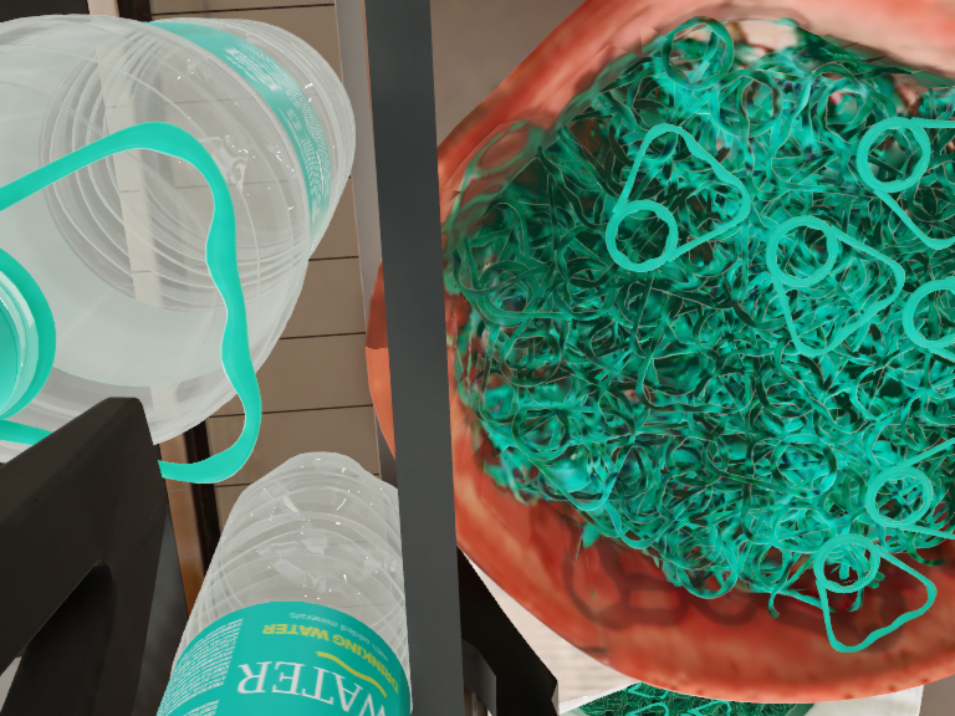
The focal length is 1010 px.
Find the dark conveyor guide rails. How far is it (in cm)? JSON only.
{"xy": [404, 313], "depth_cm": 32.6}
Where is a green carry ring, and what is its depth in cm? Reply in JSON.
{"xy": [719, 170], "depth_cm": 45.1}
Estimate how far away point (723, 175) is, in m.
0.452
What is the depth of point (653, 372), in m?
0.524
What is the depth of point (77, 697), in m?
0.080
